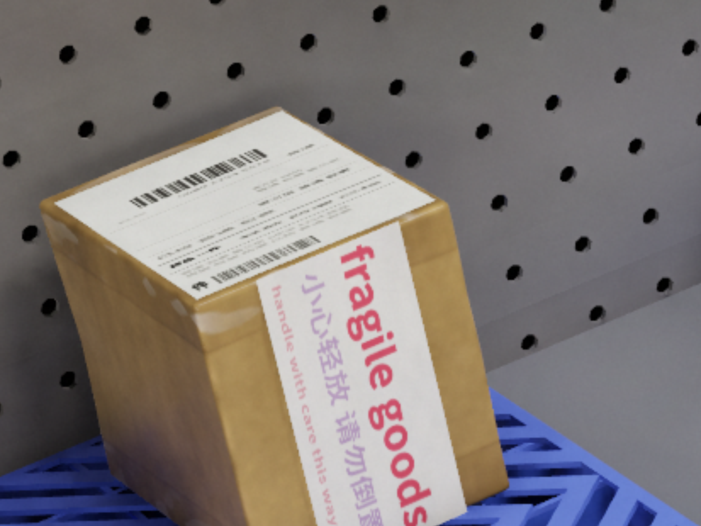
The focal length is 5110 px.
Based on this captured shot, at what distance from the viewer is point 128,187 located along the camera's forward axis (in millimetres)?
1477

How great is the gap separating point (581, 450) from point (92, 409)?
165mm

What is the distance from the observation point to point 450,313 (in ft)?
4.692

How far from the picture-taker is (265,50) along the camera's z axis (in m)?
1.536

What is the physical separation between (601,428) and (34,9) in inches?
8.51

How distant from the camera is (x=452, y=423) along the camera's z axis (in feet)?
4.728

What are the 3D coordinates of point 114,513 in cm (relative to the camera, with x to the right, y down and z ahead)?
(-7.0, 7.4, 151.6)

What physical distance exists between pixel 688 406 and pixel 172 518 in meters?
0.171

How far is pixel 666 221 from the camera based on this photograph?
1.620m

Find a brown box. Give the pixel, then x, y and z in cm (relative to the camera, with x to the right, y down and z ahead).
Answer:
[252, 346], at (-2.7, 2.3, 140.4)

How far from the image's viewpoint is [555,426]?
1557 mm

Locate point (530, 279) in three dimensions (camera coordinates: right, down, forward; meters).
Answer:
(0.057, 0.005, 1.604)

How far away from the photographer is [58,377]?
1539 millimetres

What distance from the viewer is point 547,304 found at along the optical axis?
5.281ft
